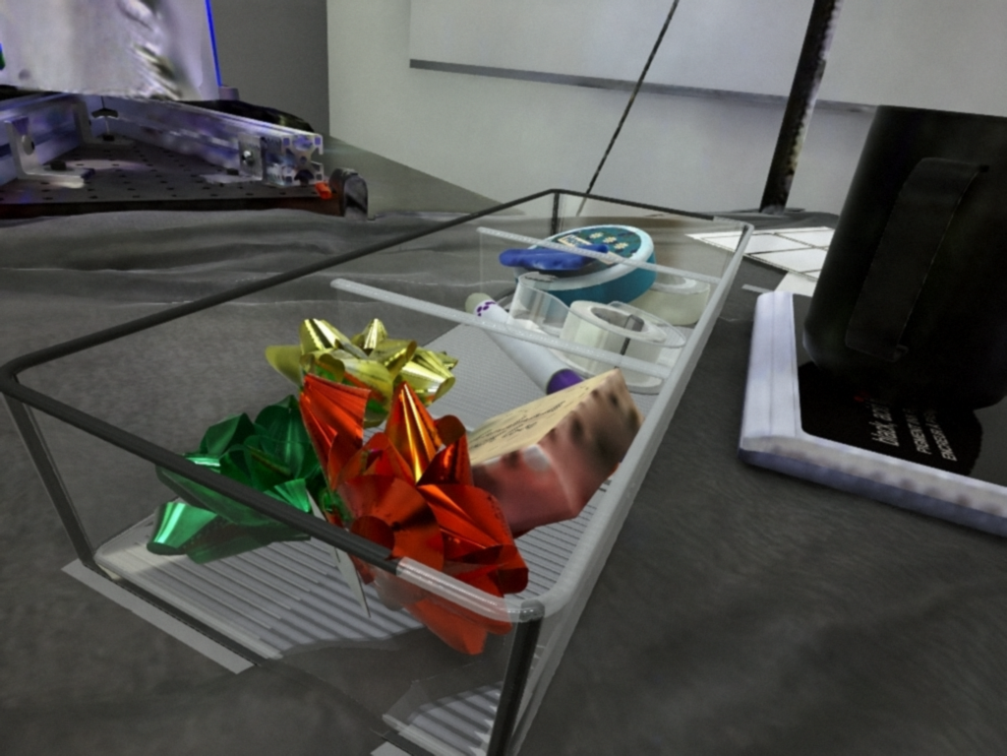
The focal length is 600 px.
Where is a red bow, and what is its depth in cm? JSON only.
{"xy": [415, 521], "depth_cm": 9.2}
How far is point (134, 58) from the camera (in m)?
0.443
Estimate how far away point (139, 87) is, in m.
0.449
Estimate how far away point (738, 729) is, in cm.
12.9
